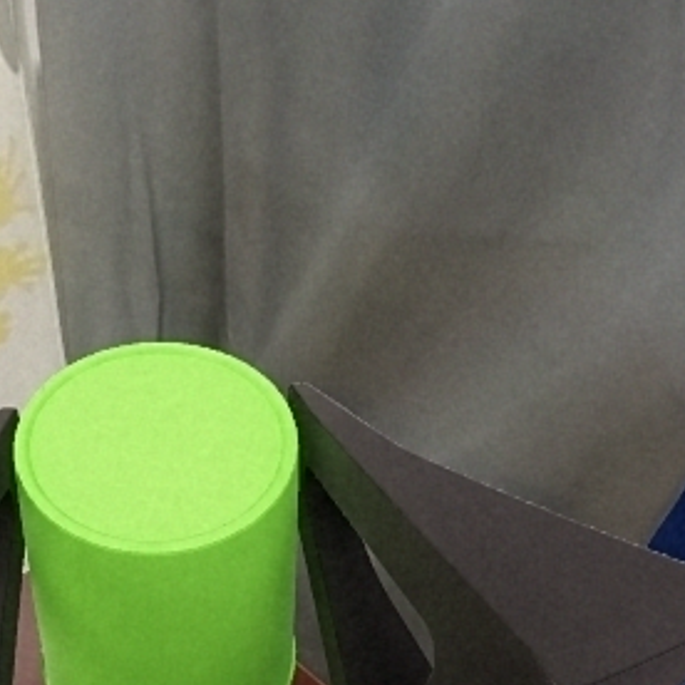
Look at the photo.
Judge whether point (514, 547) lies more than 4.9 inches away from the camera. Nope.
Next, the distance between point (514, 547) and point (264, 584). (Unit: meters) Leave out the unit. 0.051
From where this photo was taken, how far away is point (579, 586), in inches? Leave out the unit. 2.1
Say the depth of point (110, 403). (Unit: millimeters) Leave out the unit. 100
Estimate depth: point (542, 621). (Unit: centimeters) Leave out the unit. 4.9
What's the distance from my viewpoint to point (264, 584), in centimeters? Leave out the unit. 10.0
